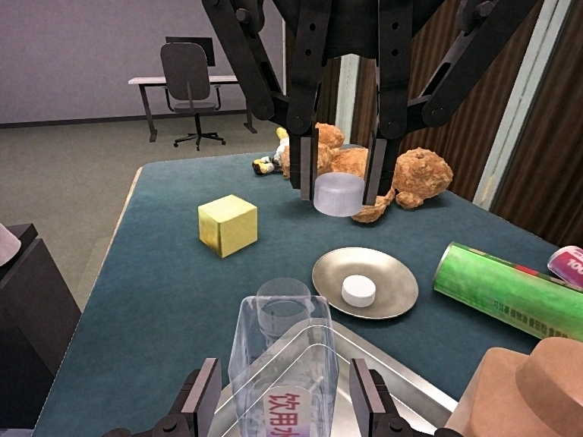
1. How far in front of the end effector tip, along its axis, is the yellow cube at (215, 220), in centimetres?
25.7 centimetres
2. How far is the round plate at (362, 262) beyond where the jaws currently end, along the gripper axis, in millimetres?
255 millimetres
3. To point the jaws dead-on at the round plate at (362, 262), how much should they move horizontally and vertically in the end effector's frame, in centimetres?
right: 10.6 centimetres, down: 2.0 centimetres
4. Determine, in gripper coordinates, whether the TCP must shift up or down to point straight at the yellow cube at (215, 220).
up
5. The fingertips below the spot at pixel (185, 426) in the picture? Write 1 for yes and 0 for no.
0
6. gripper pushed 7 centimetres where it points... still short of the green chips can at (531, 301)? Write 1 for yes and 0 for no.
1
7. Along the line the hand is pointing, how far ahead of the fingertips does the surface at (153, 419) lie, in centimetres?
6.6 centimetres
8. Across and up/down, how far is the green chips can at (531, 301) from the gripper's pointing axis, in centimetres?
right: 24.0 centimetres, down: 1.8 centimetres
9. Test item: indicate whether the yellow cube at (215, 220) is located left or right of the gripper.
left
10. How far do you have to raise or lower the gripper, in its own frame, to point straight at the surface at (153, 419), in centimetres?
down: 9.5 centimetres
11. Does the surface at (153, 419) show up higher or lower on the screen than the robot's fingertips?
lower
